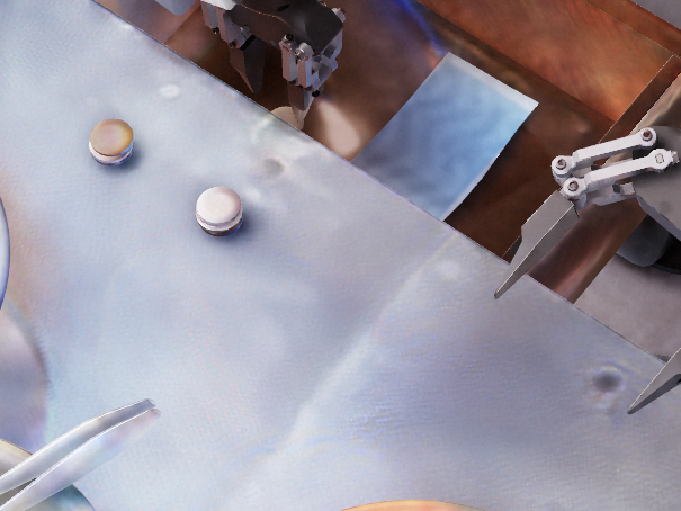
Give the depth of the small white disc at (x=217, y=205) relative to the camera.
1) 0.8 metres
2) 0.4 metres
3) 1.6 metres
3
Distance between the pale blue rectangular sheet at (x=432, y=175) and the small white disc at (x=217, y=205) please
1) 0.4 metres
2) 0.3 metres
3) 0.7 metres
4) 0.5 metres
2
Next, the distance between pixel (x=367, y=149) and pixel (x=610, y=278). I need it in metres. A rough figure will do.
0.3 metres
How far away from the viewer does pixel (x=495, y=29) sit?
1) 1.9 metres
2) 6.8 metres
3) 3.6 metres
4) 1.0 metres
1
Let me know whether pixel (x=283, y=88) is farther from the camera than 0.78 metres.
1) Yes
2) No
1
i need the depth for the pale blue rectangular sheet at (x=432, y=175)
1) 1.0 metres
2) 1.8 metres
2
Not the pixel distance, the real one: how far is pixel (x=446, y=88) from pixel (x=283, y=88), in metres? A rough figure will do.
0.1 metres
